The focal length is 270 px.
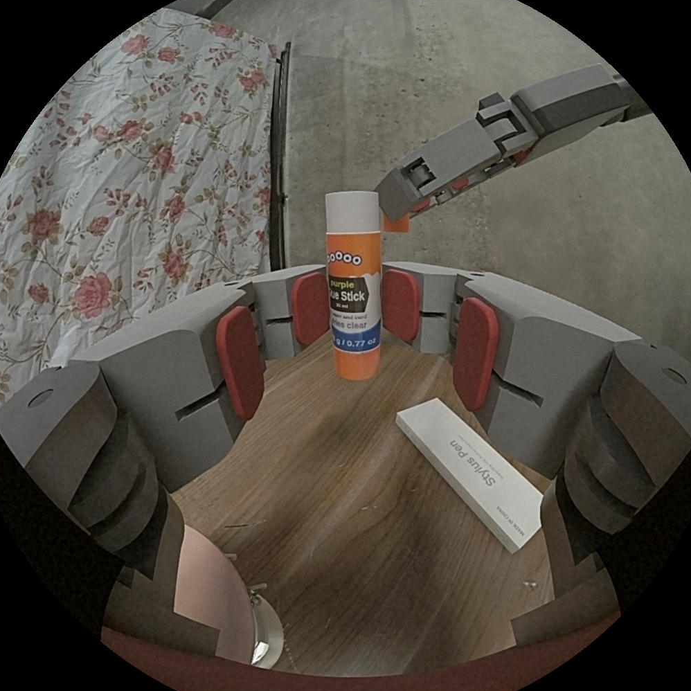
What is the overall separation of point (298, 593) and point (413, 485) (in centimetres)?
13.8

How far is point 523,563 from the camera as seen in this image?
0.127m

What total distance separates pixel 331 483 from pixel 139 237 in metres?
0.557

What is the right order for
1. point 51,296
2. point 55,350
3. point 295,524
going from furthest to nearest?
point 55,350, point 51,296, point 295,524

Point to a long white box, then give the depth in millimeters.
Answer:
(479, 487), 188 millimeters

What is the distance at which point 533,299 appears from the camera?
0.056 meters

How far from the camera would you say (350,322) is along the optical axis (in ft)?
0.427

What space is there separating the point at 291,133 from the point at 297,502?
0.921 meters

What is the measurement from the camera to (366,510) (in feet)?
0.638

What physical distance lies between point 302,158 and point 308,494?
838 millimetres

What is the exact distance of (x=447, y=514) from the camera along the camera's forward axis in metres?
0.184

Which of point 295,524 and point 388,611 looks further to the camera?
point 295,524

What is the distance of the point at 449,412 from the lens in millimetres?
279

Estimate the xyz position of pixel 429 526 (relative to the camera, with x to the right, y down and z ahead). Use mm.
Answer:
(69, 149, 176)

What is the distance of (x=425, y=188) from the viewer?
172 millimetres

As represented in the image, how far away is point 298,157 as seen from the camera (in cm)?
66.4

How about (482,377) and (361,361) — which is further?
(361,361)

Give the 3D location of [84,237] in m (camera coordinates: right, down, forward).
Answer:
(-0.480, -0.198, 0.287)
